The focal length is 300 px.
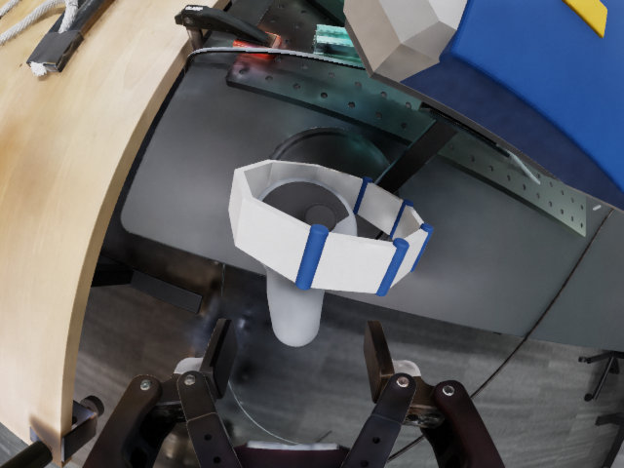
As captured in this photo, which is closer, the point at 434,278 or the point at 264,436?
the point at 434,278

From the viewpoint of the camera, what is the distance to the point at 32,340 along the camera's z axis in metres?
0.191

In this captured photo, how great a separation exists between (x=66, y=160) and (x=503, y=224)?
1.464 feet

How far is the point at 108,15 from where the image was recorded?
24.1 cm

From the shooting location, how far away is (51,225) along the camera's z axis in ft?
0.687

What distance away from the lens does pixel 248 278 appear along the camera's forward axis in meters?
0.945

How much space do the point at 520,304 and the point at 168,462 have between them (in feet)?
4.079

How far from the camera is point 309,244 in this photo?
9.1cm

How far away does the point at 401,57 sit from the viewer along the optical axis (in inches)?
3.15

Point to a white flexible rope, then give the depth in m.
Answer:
(69, 6), 0.201 m

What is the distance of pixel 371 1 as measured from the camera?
6.8cm

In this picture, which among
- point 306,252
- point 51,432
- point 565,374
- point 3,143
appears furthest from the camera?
point 565,374

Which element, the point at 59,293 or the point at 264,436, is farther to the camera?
the point at 264,436

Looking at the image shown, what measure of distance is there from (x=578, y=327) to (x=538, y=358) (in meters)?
1.219

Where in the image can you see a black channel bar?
(61, 48)

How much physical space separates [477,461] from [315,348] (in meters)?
0.936

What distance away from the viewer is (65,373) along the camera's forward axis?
198 mm

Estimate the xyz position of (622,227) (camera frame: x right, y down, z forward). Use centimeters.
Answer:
(53.4, -1.1, 31.1)

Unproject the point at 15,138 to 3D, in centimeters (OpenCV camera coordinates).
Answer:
(-34.4, -11.0, 20.9)
